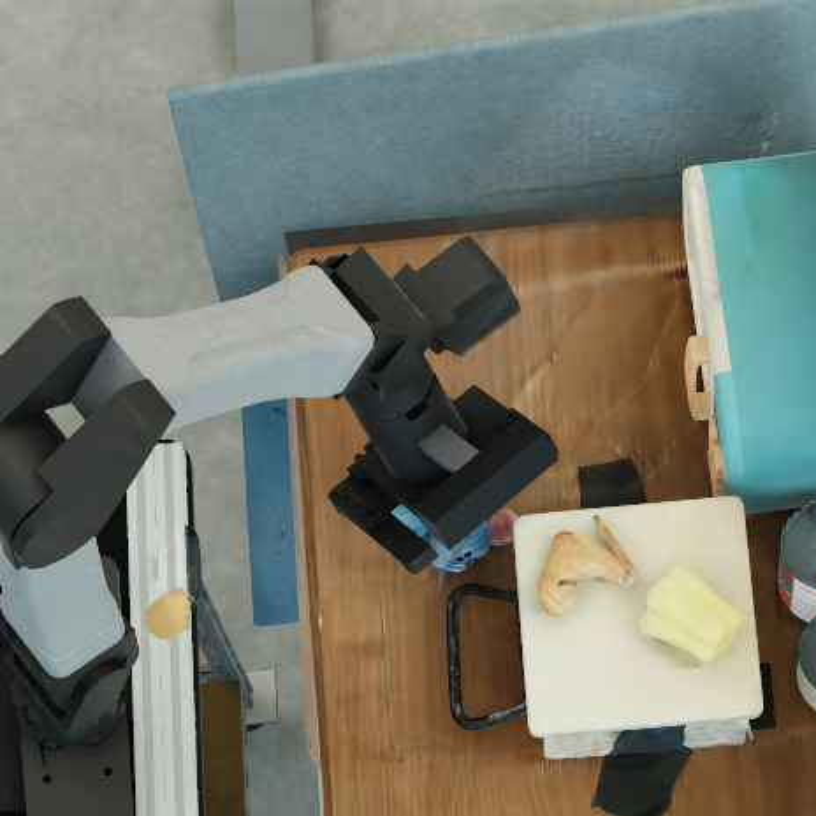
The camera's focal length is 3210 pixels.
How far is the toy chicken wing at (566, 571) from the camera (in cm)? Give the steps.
Actual span ~ 6.2 cm
Edge pixels: (536, 585), (622, 547)
Apparent span = sqrt((622 - 536)**2 + (585 - 547)**2) = 94 px
Distance = focal length * actual span / apparent span = 3210 * 6.2 / 94 = 211.7 cm
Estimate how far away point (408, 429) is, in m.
2.020
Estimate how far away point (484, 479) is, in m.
1.981
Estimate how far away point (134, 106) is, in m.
3.031
